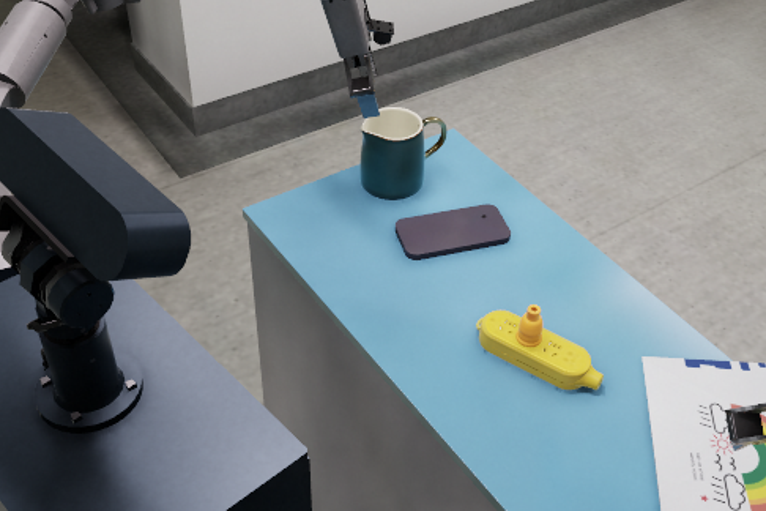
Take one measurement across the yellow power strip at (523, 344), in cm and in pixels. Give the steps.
Actual size ≈ 18.2 cm
Opposite edges: (477, 321), (601, 383)
Size in the image = √((601 − 477)² + (383 − 321)²) = 139 px
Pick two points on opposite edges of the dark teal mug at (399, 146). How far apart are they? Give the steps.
Actual size ≈ 14.3 cm
Opposite edges: (385, 200), (409, 110)
Size in the image = √((409 − 385)² + (200 − 110)²) = 93 px
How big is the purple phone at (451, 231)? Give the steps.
Actual size ≈ 16.8 cm
Opposite edges: (398, 241), (505, 222)
Size in the image = √((505 − 398)² + (241 − 222)²) = 109 px
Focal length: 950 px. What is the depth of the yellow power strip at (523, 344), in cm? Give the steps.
Distance from the camera = focal length × actual size / size in the image = 950 × 18.2 / 139 = 124.4 cm
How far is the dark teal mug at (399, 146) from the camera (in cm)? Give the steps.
Distance from the camera = focal length × actual size / size in the image = 950 × 14.3 / 93 = 146.1 cm
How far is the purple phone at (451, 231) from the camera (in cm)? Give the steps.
Distance from the camera = focal length × actual size / size in the image = 950 × 16.8 / 109 = 146.4 cm
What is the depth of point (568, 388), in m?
1.22
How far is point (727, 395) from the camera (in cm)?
123.2
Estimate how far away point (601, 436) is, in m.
1.17
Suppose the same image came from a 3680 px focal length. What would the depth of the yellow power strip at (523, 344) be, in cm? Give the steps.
Distance from the camera = focal length × actual size / size in the image = 3680 × 18.2 / 139 = 481.8 cm
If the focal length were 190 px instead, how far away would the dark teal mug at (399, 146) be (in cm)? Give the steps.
Distance from the camera = focal length × actual size / size in the image = 190 × 14.3 / 93 = 29.2 cm
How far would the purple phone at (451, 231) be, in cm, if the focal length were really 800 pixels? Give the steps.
Distance from the camera = focal length × actual size / size in the image = 800 × 16.8 / 109 = 123.3 cm
